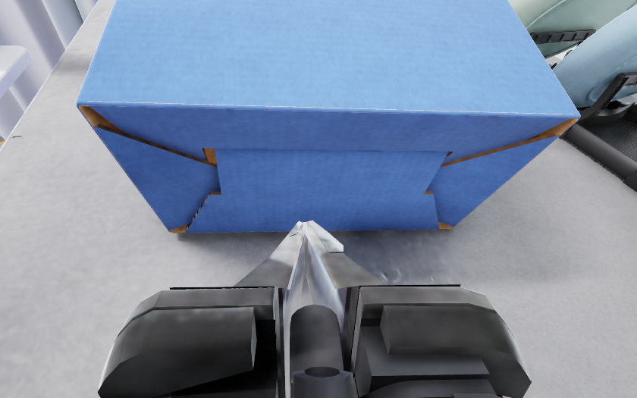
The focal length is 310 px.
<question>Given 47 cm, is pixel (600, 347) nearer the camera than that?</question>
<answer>yes</answer>
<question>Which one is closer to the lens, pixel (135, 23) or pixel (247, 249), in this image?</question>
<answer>pixel (135, 23)</answer>
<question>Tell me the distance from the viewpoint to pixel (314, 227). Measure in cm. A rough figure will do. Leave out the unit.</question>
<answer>13</answer>
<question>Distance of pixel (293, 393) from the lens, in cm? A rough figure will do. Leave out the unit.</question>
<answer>5</answer>
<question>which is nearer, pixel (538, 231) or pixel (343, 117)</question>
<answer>pixel (343, 117)</answer>
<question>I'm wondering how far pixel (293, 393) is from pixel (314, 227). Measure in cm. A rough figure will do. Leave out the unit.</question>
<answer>8</answer>
